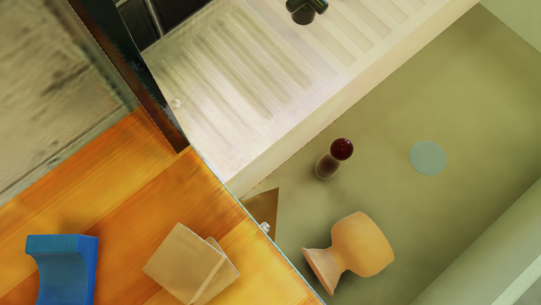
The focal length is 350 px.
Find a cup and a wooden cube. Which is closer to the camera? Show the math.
Cup: pixel (352, 236), depth ≈ 26.6 cm
Wooden cube: pixel (189, 274), depth ≈ 17.5 cm
Comparison: 17.5 < 26.6
Closer to the camera: wooden cube
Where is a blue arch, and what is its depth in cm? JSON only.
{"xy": [78, 255], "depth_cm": 20.1}
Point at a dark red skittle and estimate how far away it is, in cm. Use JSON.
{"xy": [342, 148], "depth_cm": 25.7}
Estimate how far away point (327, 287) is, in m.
0.264
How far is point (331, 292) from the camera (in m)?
0.267
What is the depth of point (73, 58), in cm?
17.6
